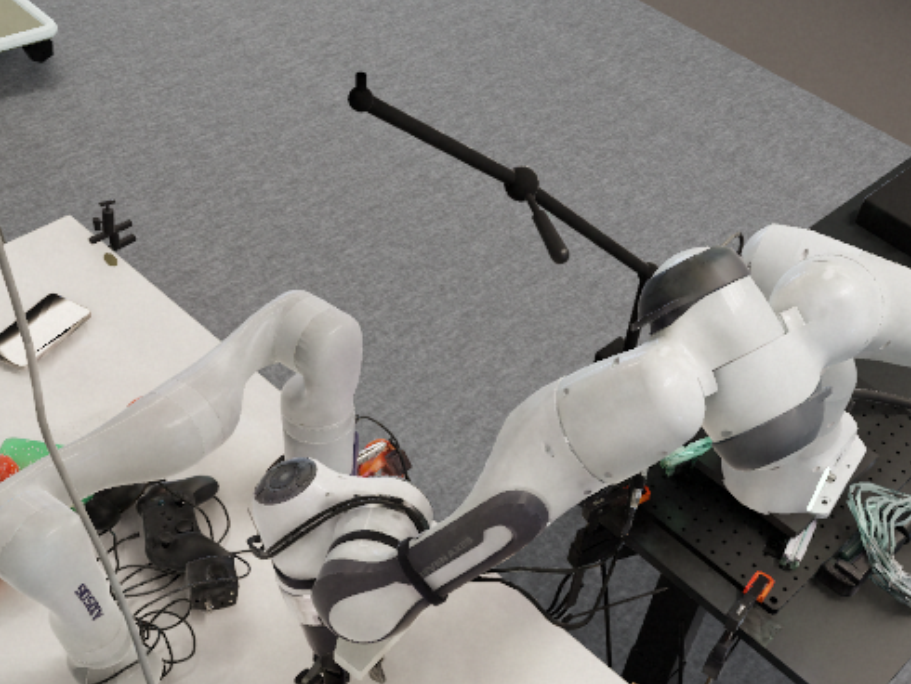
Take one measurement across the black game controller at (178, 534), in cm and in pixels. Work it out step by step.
True size ≈ 7.9 cm
Edge pixels: (149, 559), (196, 519)
Apparent size = √((196 - 149)² + (559 - 519)²) = 62 px
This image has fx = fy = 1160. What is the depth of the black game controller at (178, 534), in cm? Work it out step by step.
Depth = focal length × true size / apparent size = 1160 × 7.9 / 62 = 147.8 cm
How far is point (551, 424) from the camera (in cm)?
104.1
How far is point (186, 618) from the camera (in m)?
1.483
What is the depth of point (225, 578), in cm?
145.8
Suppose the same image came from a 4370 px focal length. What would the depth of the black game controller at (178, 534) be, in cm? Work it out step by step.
Depth = focal length × true size / apparent size = 4370 × 7.9 / 62 = 556.8 cm
